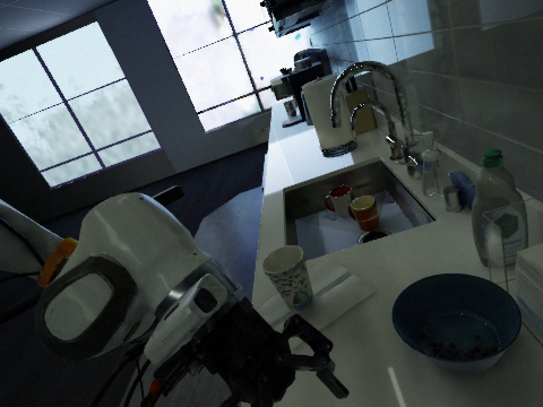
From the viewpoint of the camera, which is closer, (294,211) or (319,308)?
(319,308)

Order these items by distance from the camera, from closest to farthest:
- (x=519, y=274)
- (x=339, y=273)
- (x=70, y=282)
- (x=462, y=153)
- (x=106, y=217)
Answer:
(x=70, y=282), (x=106, y=217), (x=519, y=274), (x=339, y=273), (x=462, y=153)

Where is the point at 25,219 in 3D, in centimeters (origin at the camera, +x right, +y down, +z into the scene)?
(-31.8, 2.1, 46.4)

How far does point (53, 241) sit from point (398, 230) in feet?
3.265

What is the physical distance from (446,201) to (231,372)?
0.708 m

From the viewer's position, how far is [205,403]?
66.48 inches

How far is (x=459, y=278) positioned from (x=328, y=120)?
1007 millimetres

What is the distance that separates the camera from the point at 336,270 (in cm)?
80.3

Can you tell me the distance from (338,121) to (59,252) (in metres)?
0.837

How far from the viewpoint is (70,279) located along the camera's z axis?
1.132ft

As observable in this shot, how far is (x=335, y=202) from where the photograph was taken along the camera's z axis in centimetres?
132.1

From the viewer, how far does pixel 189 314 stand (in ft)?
0.993

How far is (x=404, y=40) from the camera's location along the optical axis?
3.267ft

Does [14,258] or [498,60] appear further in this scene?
[498,60]

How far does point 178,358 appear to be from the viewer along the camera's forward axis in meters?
0.412

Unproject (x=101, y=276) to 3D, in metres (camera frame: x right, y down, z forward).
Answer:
(-0.166, 0.071, 0.346)

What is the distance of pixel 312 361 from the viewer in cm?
38.7
